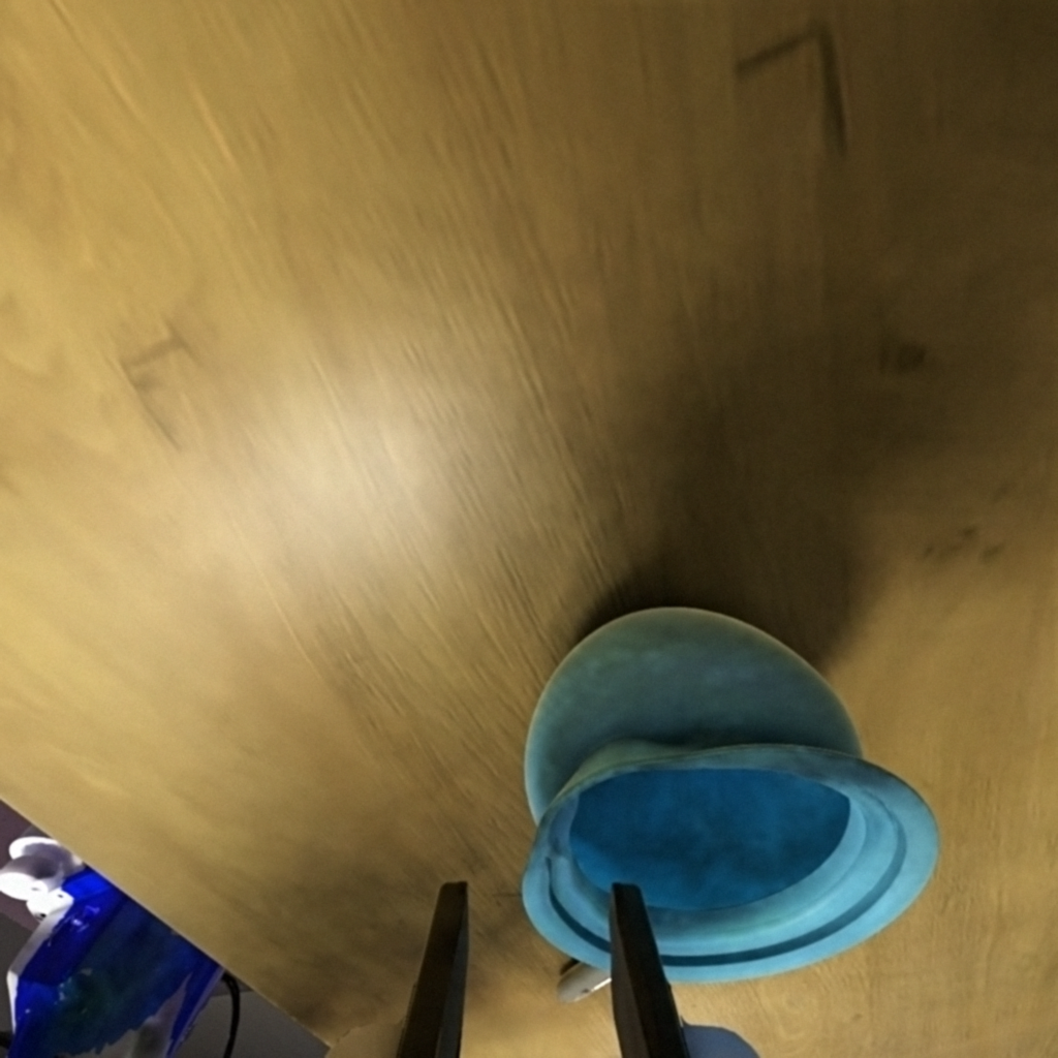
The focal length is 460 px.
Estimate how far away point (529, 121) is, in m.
0.110
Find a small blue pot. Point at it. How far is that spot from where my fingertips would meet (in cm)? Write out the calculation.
Where the fingertips would meet: at (539, 915), depth ≈ 10.9 cm
Small blue pot: at (655, 794), depth ≈ 18.4 cm
Forward = object depth − fingertip depth = 18.4 − 10.9 = 7.5 cm
Right of the fingertips ≈ 4.8 cm
Down from the fingertips ≈ 1.4 cm
Distance = √(forward² + right² + down²) = √(7.5² + 4.8² + 1.4²) = 9.0 cm
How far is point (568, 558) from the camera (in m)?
0.162
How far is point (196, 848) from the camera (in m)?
0.240
